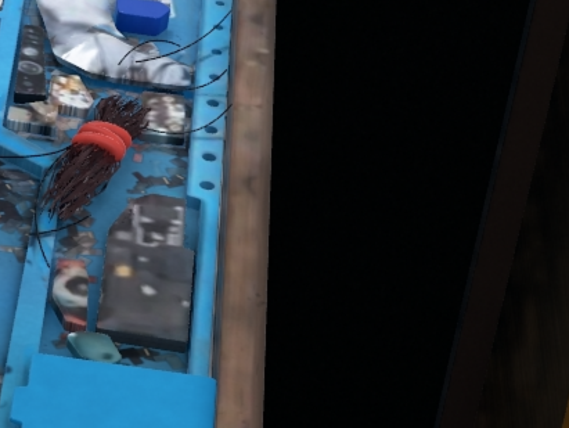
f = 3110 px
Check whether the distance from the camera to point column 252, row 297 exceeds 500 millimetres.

Yes

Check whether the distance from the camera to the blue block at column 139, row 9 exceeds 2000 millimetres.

No

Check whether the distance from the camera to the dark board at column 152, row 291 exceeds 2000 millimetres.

No

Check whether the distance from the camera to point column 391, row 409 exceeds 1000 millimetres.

Yes

